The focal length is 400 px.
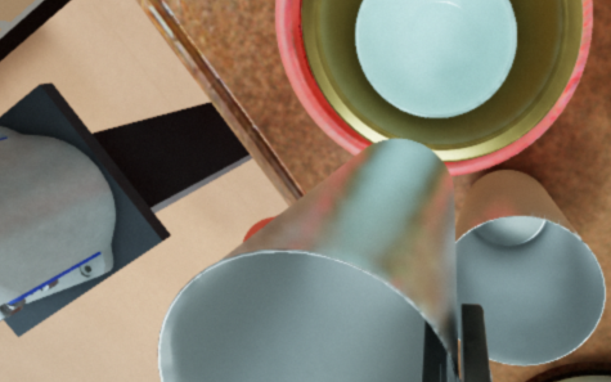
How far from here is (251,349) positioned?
0.161m

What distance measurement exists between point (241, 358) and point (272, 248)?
0.066 metres

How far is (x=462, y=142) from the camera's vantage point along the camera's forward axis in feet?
0.882

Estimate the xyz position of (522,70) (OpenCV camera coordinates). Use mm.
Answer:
(174, -94, 275)

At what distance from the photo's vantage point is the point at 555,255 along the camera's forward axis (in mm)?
315

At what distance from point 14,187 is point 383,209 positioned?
429mm

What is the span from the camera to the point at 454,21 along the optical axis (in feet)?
0.976

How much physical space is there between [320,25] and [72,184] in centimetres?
32.0

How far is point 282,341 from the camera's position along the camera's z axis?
169mm

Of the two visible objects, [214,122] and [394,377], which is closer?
[394,377]

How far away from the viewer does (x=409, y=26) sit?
1.036ft

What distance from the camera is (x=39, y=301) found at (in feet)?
2.010

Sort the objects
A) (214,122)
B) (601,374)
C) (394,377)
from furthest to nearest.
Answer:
1. (214,122)
2. (601,374)
3. (394,377)

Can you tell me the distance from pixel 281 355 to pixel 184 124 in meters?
0.591

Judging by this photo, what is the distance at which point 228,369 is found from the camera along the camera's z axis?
0.153m

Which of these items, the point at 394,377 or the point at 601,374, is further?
the point at 601,374

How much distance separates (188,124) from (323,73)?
1.516 ft

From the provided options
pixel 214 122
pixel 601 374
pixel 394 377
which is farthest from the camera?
pixel 214 122

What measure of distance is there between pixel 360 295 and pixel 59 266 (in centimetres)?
38.9

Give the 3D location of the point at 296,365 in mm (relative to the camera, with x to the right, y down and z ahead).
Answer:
(2, 59, 166)

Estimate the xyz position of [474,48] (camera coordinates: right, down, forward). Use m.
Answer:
(0.141, -0.119, 0.298)

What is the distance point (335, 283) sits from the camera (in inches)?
7.70
